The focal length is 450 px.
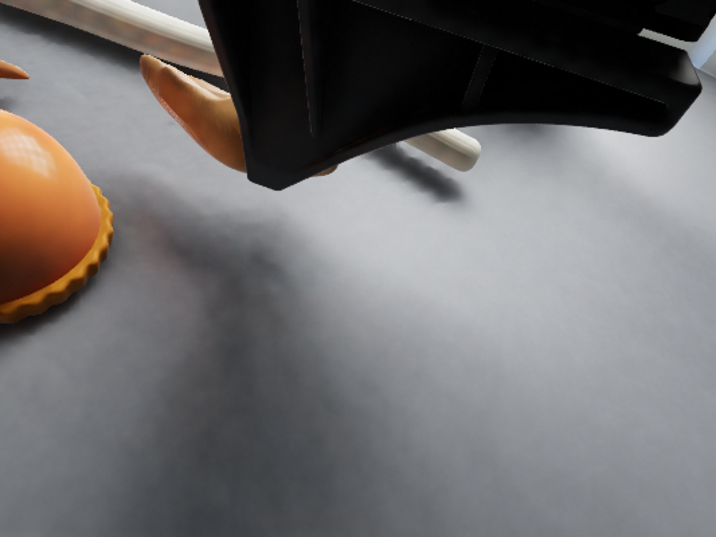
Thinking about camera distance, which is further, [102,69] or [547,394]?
[102,69]

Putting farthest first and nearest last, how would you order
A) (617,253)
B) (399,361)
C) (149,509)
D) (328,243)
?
(617,253), (328,243), (399,361), (149,509)

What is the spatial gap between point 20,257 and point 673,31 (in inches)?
6.68

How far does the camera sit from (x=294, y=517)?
0.403 feet

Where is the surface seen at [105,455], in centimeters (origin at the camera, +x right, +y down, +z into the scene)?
(-6.8, 5.1, 12.5)

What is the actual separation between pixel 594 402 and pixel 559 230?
0.278 ft

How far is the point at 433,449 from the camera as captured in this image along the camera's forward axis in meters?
0.140

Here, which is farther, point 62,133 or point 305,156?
point 62,133

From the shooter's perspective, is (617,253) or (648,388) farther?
(617,253)

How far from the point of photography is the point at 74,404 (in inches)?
5.16

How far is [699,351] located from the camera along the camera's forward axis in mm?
181

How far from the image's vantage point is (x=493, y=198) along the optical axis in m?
0.217

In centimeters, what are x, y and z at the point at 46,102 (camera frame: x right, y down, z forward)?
(-13.7, -7.3, 20.4)

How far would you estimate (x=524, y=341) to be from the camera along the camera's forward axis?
6.67 inches

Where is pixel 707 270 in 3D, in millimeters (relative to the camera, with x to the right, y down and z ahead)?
(168, 1, 211)

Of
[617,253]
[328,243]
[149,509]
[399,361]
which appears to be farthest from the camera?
[617,253]

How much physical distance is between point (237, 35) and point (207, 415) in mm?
104

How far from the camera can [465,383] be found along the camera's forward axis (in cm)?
15.5

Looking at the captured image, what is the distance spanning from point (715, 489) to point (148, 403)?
0.604ft

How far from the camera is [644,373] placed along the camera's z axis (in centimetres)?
17.0

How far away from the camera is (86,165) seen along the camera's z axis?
185 mm

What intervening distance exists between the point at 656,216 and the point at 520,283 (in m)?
0.103

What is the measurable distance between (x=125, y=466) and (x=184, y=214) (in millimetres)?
93
